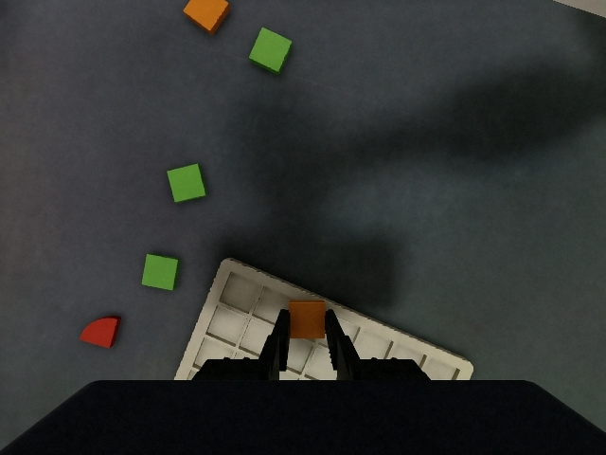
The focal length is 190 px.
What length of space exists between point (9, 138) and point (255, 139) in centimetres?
20.6

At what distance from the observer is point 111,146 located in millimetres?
158

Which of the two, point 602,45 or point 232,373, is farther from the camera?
point 602,45

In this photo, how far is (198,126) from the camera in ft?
0.52

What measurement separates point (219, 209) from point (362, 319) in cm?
15.0

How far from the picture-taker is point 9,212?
6.30 inches

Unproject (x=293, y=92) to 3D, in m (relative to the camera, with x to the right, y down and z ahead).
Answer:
(-0.008, -0.112, 0.156)

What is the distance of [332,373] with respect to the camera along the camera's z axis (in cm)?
16.0

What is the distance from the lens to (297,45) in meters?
0.15

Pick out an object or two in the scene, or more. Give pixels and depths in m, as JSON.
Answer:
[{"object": "green square tile", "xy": [182, 189], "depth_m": 0.155}, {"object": "red quarter-circle tile", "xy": [104, 329], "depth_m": 0.158}, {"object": "orange square tile", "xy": [303, 318], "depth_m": 0.135}]

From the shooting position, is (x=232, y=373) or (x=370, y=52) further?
(x=370, y=52)

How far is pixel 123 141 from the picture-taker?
158 millimetres

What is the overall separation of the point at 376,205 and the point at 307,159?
6.9cm

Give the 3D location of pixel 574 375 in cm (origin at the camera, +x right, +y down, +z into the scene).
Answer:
(23.4, 12.8, 16.3)

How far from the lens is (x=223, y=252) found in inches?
6.32

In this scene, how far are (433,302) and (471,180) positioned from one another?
108 millimetres

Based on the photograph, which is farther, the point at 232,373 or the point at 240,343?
the point at 240,343

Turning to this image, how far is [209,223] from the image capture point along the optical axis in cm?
16.0
